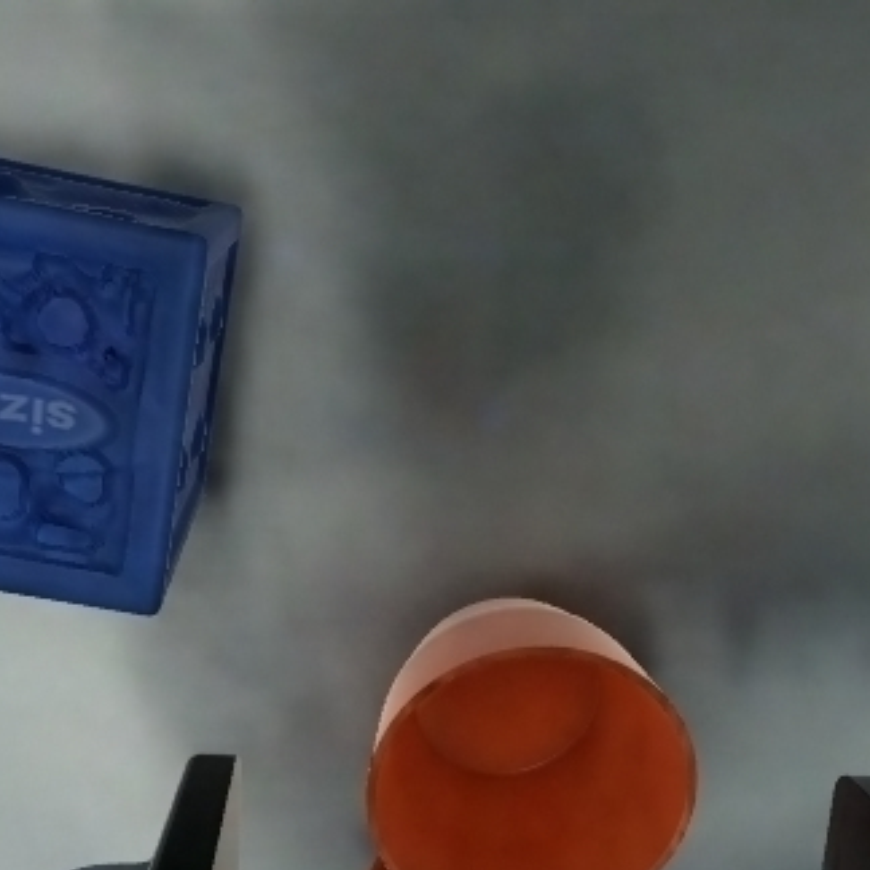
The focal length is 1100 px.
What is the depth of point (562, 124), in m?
0.183
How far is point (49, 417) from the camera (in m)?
0.143
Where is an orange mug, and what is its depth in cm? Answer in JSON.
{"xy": [586, 798], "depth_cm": 21.2}
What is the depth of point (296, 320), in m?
0.193
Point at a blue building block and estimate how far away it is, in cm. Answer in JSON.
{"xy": [81, 315], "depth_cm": 14.0}
